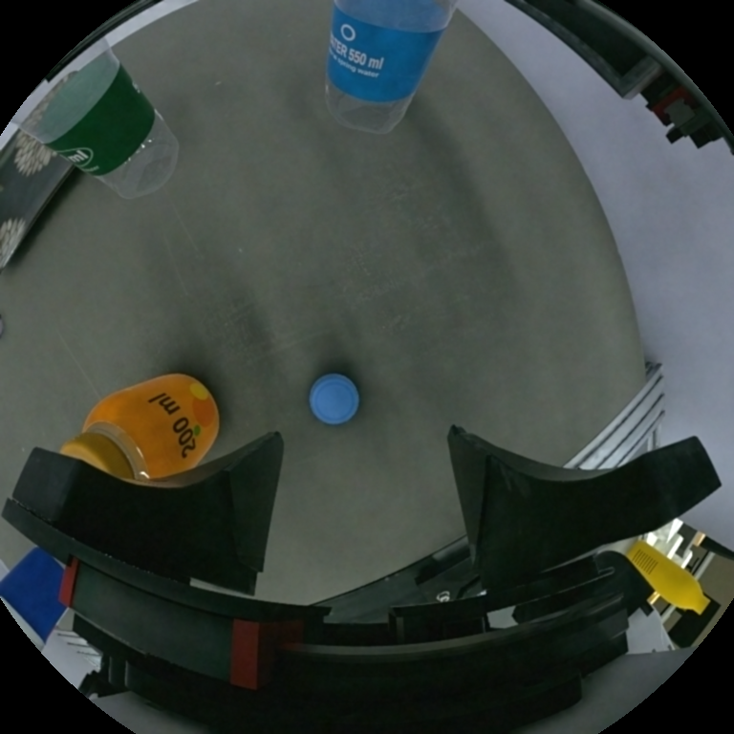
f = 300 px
Sideways distance, fingertips to the surface at (482, 431)? No need to be exact.
=> 0.10 m right
What is the forward (approach-axis) distance from the jaw tips to the blue bottle cap at (342, 399)? No need to be exact.
=> 0.05 m
Where is the surface at (623, 146) left-right relative to the gripper fingers, and how far? No need to be exact.
=> 0.30 m right
